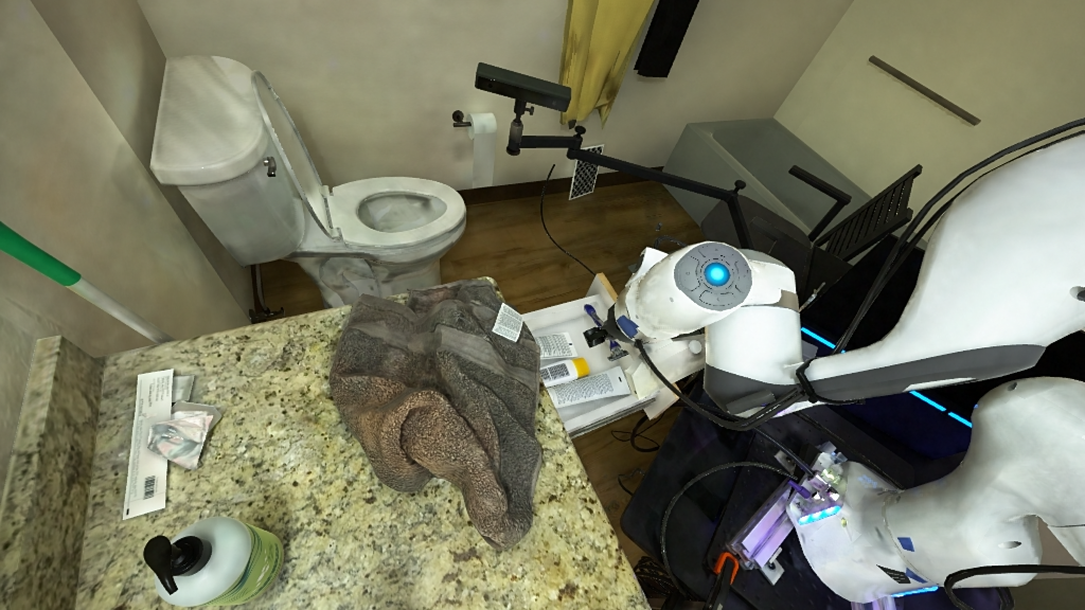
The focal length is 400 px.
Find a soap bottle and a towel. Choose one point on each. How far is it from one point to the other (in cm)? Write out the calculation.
Soap bottle: pixel (253, 551), depth ≈ 36.8 cm
Towel: pixel (411, 381), depth ≈ 57.1 cm
Offset across the image ≈ 14.2 cm
Depth offset = 57.1 − 36.8 = 20.3 cm
Distance = √(offset across the image² + depth offset²) = √(14.2² + 20.3²) = 24.8 cm
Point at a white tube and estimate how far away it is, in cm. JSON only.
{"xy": [616, 381], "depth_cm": 78.7}
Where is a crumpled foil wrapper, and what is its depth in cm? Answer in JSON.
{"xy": [187, 449], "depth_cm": 47.3}
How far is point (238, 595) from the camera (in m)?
0.374
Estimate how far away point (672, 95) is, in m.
2.089
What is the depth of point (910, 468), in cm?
81.1
